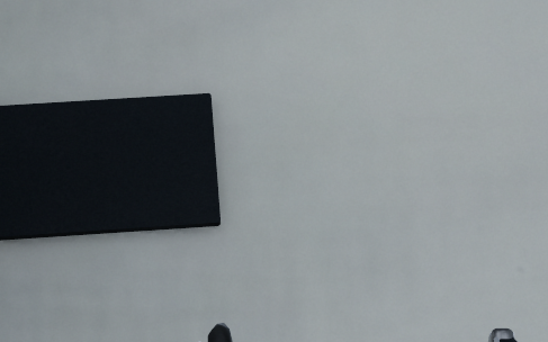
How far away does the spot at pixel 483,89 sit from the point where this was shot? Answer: The spot at pixel 483,89 sits about 409 mm away.
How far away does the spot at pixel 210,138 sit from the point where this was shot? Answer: The spot at pixel 210,138 sits about 391 mm away.
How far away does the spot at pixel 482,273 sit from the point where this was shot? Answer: The spot at pixel 482,273 sits about 359 mm away.
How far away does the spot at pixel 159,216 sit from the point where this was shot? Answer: The spot at pixel 159,216 sits about 370 mm away.
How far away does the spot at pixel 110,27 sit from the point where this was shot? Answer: The spot at pixel 110,27 sits about 430 mm away.
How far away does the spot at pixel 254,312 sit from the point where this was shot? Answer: The spot at pixel 254,312 sits about 350 mm away.
